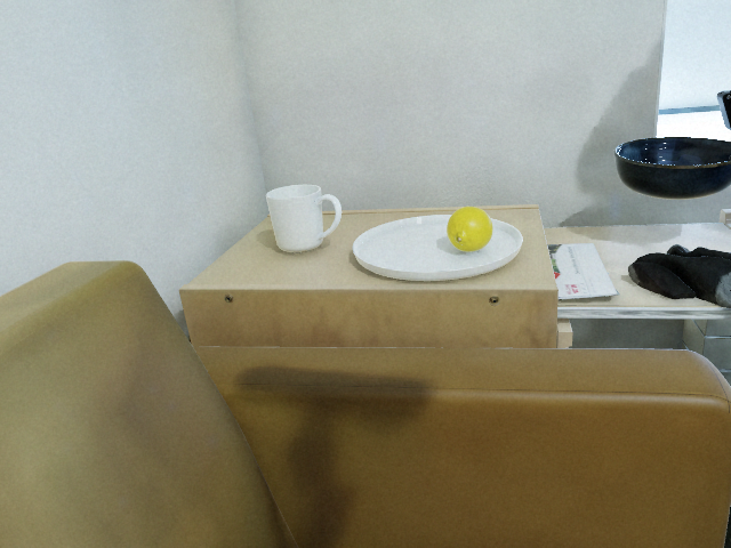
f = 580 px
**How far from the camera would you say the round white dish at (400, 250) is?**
920 mm

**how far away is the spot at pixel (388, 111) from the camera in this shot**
1187 mm

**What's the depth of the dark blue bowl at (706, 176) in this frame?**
816 mm

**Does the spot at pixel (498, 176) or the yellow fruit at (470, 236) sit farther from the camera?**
the spot at pixel (498, 176)

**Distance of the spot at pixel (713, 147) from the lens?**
931 mm

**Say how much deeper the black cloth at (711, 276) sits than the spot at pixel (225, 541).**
133 mm

